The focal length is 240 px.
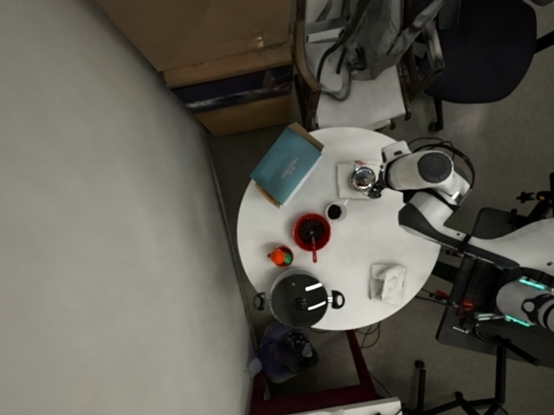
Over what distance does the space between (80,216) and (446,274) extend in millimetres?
1426

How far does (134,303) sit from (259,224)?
579 mm

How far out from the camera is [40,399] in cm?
33.5

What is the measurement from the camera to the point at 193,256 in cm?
106.4

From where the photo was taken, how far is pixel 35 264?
0.398 metres

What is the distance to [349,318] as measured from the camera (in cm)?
107.1

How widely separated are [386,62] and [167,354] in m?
1.389

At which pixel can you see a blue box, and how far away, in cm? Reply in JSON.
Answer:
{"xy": [286, 163], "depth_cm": 89.4}

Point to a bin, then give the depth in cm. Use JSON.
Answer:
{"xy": [286, 350], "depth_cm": 170.9}

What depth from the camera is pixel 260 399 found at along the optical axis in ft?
4.068

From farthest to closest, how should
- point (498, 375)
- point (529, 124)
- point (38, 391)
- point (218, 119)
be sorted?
point (529, 124)
point (218, 119)
point (498, 375)
point (38, 391)

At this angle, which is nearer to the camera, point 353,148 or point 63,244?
point 63,244

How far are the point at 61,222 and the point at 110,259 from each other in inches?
5.46

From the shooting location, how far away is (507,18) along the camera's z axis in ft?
4.191

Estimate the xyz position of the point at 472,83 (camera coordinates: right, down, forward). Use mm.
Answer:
(961, -590, 1305)

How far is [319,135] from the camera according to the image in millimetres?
1069

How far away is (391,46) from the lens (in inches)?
40.25

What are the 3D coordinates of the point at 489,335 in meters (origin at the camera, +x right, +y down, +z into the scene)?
(0.912, 0.561, 0.980)
